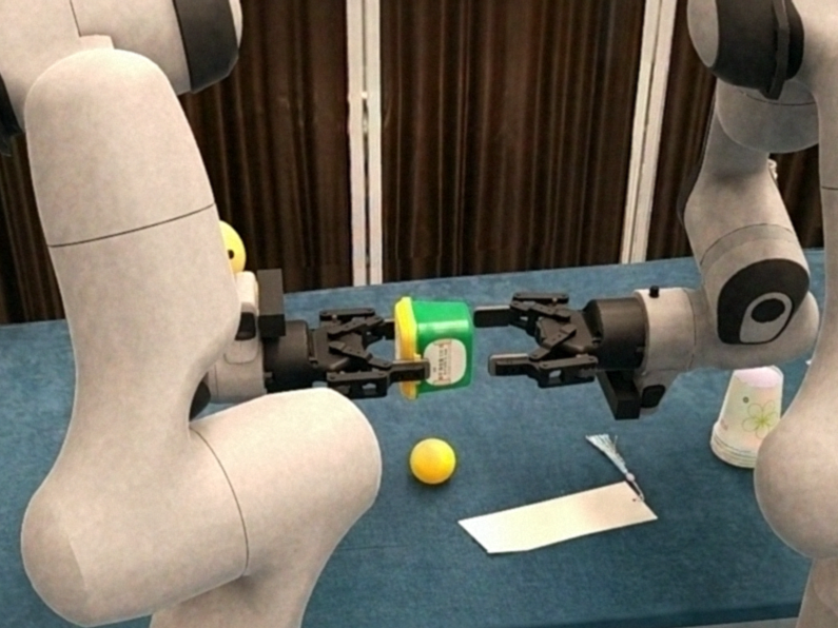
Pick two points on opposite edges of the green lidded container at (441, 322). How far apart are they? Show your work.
Real size ≈ 8.9 cm
Edge pixels: (439, 302), (445, 389)
Size in the image = sqrt((445 - 439)^2 + (389 - 302)^2) = 87 px
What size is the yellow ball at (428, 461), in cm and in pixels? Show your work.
Real size ≈ 5.0 cm
Edge pixels: (410, 461), (455, 461)
Size in the image = 455 - 410 = 45 px
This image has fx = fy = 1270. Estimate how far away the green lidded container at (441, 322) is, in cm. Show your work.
Depth = focal length * real size / size in the image = 1270 * 8.9 / 87 = 129.9 cm
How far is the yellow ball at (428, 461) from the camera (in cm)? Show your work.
Depth = focal length * real size / size in the image = 1270 * 5.0 / 45 = 141.1 cm
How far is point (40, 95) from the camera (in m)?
0.765
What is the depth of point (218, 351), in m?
0.805
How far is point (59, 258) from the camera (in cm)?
79.0
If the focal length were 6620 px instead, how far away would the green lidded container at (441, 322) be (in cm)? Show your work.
Depth = focal length * real size / size in the image = 6620 * 8.9 / 87 = 677.2 cm
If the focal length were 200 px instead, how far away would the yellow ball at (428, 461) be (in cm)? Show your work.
Depth = focal length * real size / size in the image = 200 * 5.0 / 45 = 22.2 cm
